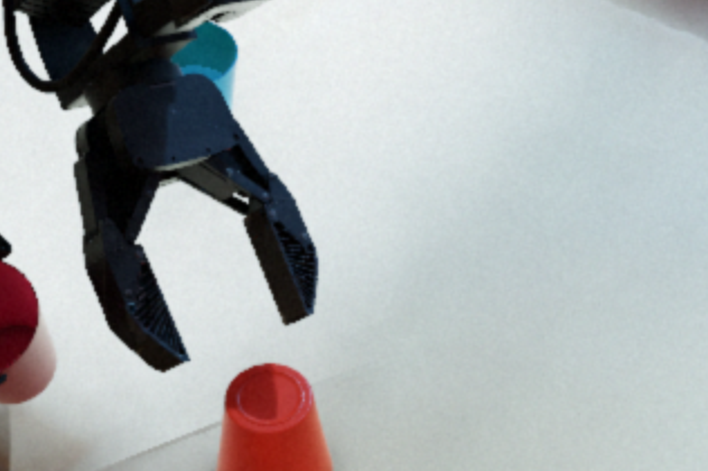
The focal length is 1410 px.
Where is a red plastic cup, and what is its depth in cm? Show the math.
Pixel: (267, 429)
Opposite edges: (220, 441), (327, 441)
Apparent span = 327 - 220 = 107 px
Real span: about 6.6 cm
Depth = focal length * real span / apparent span = 1410 * 6.6 / 107 = 87.0 cm
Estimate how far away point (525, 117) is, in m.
1.122
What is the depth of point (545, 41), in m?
1.181
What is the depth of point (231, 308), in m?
0.994
